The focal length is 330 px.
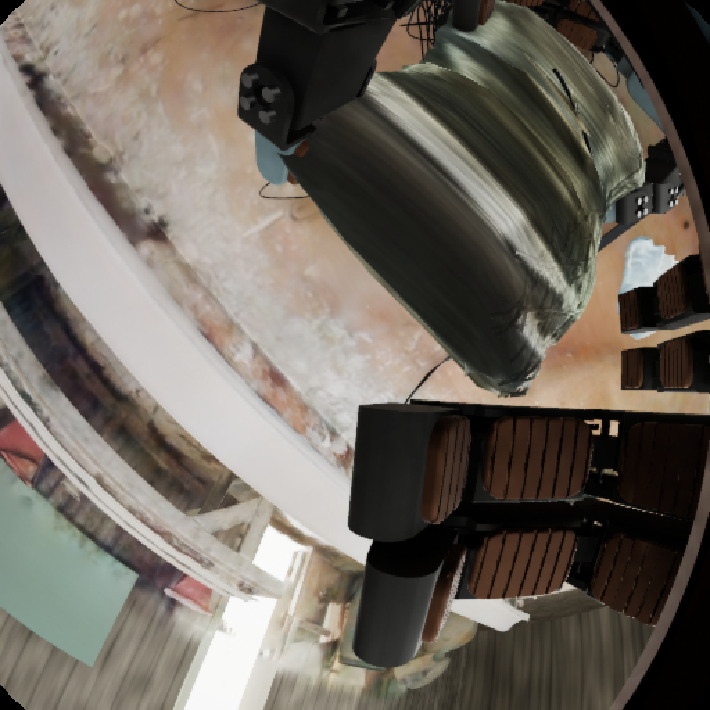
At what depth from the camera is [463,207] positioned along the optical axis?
80 mm

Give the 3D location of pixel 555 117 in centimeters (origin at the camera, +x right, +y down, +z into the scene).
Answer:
(8.0, -9.5, 9.2)

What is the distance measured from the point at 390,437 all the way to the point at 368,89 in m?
0.10

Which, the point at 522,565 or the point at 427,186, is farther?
the point at 427,186

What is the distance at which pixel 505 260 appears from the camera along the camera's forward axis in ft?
0.28

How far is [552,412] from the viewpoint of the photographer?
6.2 cm

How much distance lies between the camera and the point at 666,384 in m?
0.09

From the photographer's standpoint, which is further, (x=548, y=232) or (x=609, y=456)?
(x=548, y=232)

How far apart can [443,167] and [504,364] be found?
6.1cm

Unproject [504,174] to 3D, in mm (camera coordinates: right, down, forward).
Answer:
(46, -55, 85)

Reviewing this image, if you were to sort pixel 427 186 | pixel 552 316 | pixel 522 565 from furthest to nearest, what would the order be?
1. pixel 552 316
2. pixel 427 186
3. pixel 522 565

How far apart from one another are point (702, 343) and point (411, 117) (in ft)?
0.42

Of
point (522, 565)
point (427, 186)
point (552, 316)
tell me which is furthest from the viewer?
point (552, 316)

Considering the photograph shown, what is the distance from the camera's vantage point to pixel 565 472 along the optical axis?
5.8 centimetres

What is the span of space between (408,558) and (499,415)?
0.113ft

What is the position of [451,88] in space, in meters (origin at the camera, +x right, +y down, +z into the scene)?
(0.033, -0.091, 0.085)

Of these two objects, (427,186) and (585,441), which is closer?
(585,441)

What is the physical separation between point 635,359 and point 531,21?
0.16 m

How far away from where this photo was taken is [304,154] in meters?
0.08

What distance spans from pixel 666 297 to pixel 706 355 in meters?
0.03

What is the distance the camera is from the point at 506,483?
0.06 metres

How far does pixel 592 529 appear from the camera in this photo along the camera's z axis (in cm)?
6.5

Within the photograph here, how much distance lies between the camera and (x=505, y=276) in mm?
86
